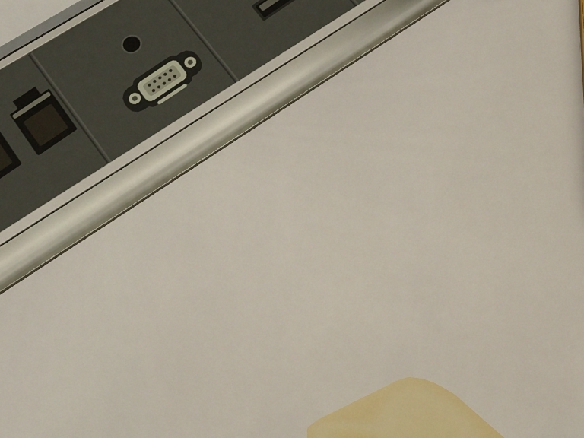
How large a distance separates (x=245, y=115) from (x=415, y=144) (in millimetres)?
62

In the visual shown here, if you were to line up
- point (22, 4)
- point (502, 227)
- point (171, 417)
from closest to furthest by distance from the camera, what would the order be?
point (171, 417)
point (502, 227)
point (22, 4)

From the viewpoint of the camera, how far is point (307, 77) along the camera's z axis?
0.946 ft

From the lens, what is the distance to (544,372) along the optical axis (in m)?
0.257

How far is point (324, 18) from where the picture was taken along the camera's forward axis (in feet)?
0.972

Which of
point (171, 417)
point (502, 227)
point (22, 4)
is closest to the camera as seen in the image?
point (171, 417)

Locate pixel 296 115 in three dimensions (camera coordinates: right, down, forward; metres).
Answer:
(0.002, -0.037, 0.287)

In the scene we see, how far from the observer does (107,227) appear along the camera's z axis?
0.894ft

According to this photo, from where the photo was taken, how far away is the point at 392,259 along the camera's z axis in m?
0.269

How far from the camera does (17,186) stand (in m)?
0.273

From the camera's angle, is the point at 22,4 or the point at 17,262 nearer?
the point at 17,262

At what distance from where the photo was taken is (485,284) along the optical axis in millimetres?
267

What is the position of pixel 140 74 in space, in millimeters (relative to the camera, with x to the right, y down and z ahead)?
(-55, -52, 288)

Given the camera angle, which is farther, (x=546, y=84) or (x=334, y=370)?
(x=546, y=84)

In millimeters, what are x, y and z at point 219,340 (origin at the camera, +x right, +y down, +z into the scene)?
(-24, 40, 260)

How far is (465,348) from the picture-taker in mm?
259

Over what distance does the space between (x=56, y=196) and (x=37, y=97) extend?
40 millimetres

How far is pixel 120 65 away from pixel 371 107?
92 mm

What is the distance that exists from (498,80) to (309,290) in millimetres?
107

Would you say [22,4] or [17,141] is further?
[22,4]

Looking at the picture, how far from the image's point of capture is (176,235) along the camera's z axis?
272 millimetres

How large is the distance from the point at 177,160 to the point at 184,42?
4.7cm

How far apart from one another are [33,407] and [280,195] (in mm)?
106
